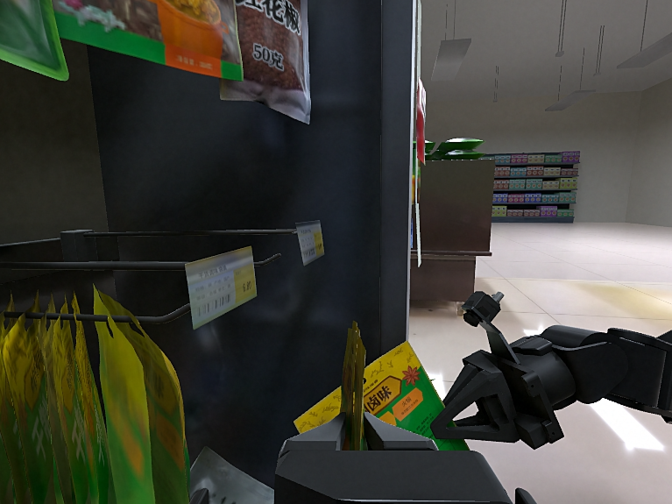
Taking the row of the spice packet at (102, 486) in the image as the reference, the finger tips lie above it.
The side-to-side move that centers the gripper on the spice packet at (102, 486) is 5.9 in left.
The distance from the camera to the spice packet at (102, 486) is 7.7 in.
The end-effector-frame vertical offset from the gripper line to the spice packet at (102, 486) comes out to 1.7 in down.
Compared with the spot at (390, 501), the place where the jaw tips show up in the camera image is higher.
